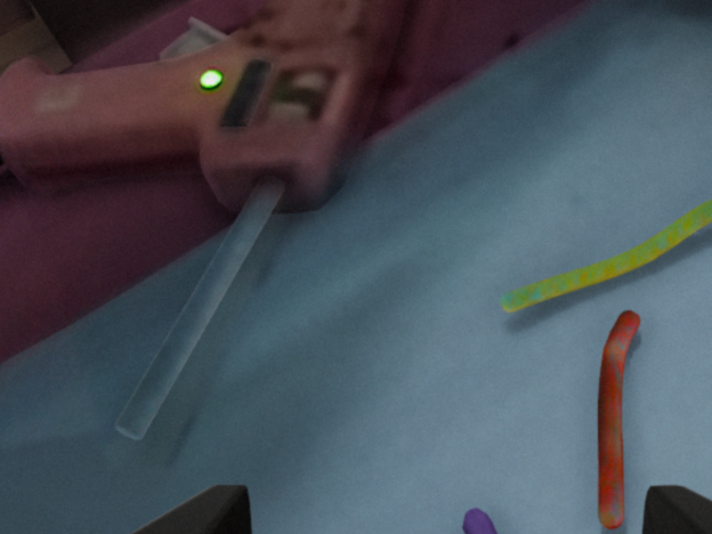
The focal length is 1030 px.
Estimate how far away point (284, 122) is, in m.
0.273
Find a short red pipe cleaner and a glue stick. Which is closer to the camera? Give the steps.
Short red pipe cleaner: pixel (606, 480), depth ≈ 21.1 cm
Glue stick: pixel (248, 227), depth ≈ 26.4 cm
Depths: 21.1 < 26.4
Closer: short red pipe cleaner
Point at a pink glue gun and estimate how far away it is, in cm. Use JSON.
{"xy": [150, 118], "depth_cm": 28.9}
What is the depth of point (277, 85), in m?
0.282
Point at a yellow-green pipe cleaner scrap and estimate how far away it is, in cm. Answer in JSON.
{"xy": [601, 268], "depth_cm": 24.3}
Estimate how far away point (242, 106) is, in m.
0.278
